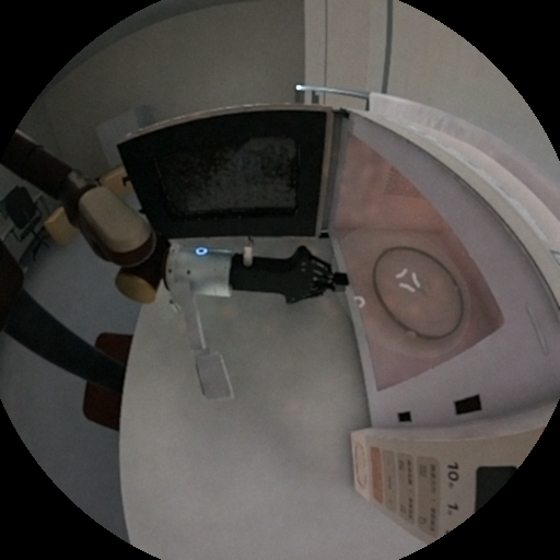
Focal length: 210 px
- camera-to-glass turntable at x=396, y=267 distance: 29cm
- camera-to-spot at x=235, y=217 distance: 37cm
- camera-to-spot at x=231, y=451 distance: 20cm
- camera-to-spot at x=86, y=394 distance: 58cm
